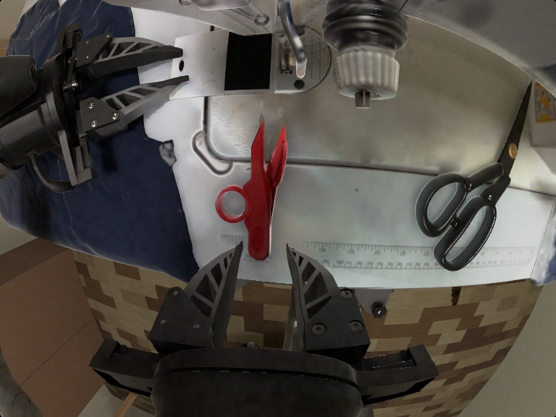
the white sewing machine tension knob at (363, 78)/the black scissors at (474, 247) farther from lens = black scissors
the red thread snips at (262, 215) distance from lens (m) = 0.186
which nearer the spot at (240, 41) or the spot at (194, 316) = spot at (194, 316)
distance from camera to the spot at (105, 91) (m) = 0.169
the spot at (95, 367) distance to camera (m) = 0.063
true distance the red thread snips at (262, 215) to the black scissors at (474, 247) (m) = 0.199
